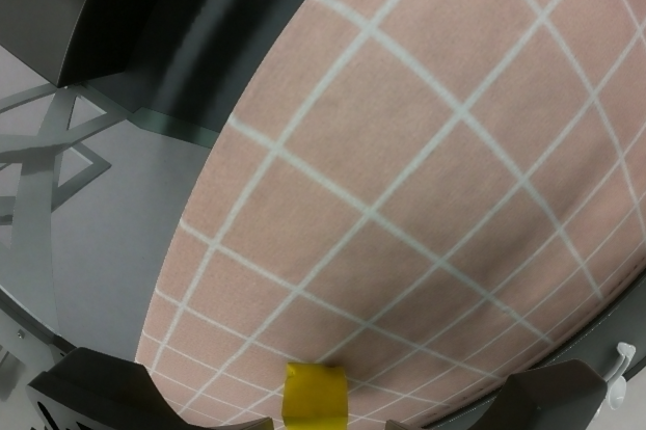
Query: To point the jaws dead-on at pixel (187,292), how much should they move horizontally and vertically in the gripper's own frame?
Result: left 2.6 inches; up 2.7 inches
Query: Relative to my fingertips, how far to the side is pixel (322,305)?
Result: left 0.1 inches
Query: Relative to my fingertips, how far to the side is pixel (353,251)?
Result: right 0.4 inches
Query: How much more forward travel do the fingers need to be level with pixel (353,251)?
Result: 0.3 inches
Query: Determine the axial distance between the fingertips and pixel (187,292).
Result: 0.5 inches
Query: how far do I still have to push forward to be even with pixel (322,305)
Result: 0.7 inches
